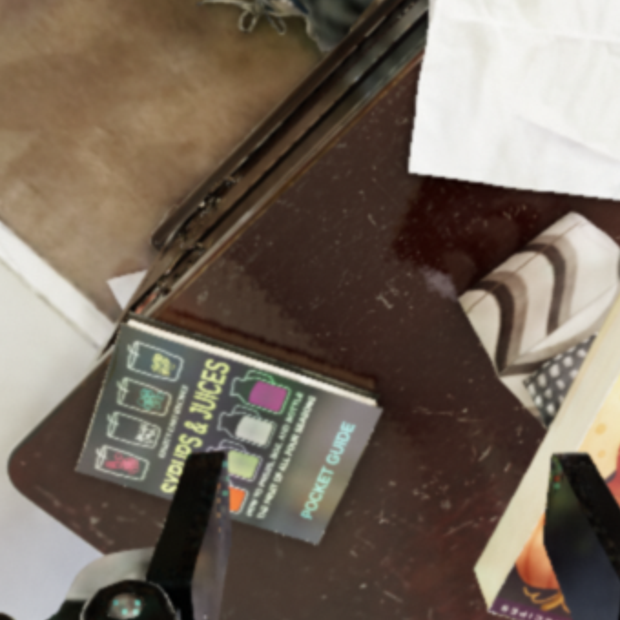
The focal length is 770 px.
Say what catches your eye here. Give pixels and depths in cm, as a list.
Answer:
- black book (281, 465): 64.2 cm
- box (526, 292): 53.5 cm

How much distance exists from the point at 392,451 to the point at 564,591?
53.8cm

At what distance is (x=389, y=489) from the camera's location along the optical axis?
2.241ft

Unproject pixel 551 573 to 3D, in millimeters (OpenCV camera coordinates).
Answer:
(114, 124, 358)

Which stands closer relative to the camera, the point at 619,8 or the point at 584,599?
the point at 584,599

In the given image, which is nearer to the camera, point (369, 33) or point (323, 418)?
point (323, 418)

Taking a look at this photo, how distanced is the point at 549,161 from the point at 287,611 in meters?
0.479

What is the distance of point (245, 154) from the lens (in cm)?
124.0

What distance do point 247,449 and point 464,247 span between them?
241 mm

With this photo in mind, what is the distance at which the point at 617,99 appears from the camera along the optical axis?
1.807ft

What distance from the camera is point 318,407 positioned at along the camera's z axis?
0.619 metres

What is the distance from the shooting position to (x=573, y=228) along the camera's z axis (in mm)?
558

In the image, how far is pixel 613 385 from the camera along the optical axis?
324 mm

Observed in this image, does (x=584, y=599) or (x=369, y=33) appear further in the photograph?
(x=369, y=33)

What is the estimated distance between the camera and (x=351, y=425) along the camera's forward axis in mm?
625

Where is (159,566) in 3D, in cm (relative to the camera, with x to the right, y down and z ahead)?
(-2.2, 3.8, 11.5)

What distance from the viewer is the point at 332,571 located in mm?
718

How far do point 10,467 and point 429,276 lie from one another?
0.398 metres
